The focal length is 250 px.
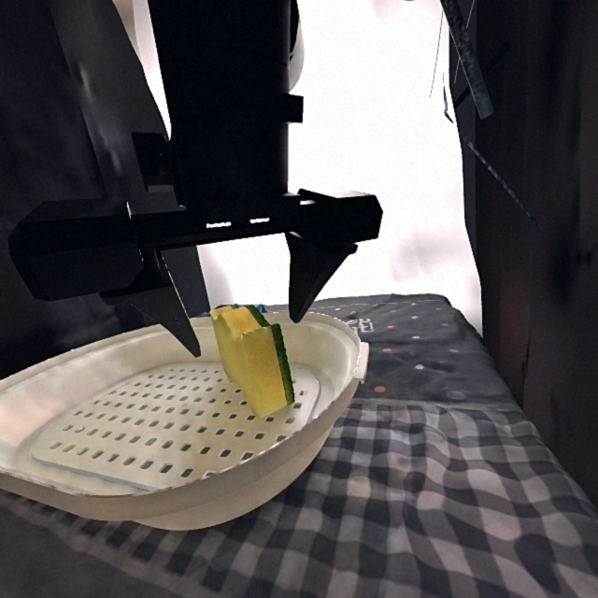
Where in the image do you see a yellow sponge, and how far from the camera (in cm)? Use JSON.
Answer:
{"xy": [235, 330], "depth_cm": 18.8}

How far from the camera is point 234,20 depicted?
89 millimetres

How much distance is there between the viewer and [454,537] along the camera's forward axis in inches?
4.17

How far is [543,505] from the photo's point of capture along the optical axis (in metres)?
0.112

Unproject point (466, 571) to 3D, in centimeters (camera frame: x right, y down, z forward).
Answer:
(6.3, 10.2, 9.5)

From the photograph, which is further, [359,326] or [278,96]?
[359,326]

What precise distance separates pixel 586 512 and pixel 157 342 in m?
0.377

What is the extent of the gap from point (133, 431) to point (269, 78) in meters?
0.245

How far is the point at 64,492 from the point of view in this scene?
0.092 m

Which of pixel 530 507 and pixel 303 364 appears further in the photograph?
pixel 303 364

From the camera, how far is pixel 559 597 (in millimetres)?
86

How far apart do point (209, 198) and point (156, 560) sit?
167 millimetres

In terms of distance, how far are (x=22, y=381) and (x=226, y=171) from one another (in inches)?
11.36

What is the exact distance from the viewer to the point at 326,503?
12.7 centimetres

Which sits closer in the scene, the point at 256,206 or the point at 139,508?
the point at 139,508

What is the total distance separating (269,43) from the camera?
9.8 cm

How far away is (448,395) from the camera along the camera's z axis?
0.619 feet

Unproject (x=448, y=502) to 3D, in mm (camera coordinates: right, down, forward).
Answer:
(70, 95, 118)
